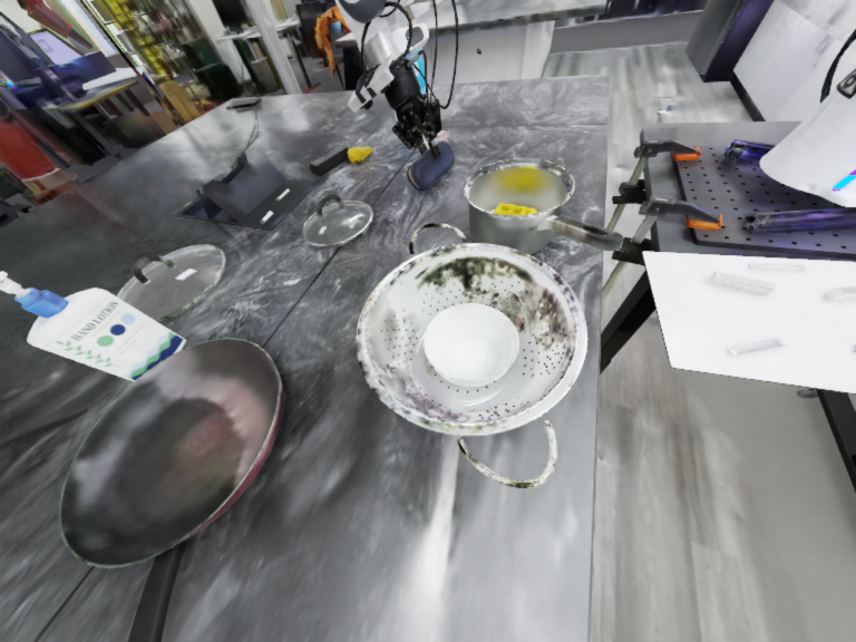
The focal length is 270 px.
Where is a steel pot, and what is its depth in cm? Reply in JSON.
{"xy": [545, 186], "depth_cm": 50.3}
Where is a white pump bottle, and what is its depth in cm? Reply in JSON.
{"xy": [136, 342], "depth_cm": 41.9}
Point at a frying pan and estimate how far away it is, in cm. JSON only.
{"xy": [163, 496], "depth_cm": 34.3}
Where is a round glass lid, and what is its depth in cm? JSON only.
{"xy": [190, 270], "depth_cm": 57.0}
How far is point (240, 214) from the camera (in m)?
0.71
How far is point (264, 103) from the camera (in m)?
1.33
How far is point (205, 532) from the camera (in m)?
0.32
